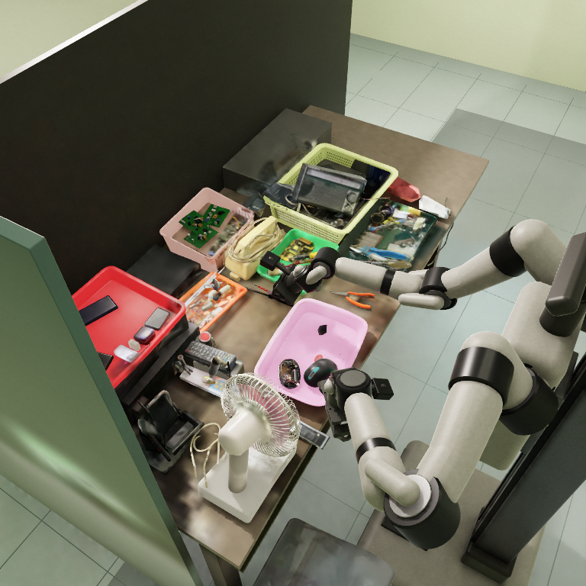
which nearer the white desk fan at x=262, y=423 or the light green basket at x=340, y=155: The white desk fan.
which nearer the spot at x=423, y=231 or the spot at x=229, y=399: The spot at x=229, y=399.
which nearer the spot at x=79, y=581 or the spot at x=491, y=294: The spot at x=79, y=581.
which nearer the dark grey radio at x=312, y=180 or the spot at x=265, y=581: The spot at x=265, y=581.
